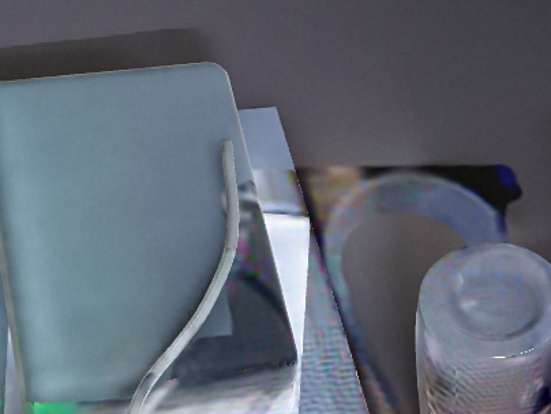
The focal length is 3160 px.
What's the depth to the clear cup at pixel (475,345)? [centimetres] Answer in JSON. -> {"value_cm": 100.8}
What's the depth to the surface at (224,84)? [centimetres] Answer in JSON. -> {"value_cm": 111.6}
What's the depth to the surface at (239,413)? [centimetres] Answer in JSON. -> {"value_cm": 105.7}
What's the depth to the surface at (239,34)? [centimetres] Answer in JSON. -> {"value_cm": 119.4}
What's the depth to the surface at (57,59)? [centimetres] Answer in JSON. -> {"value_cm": 117.6}
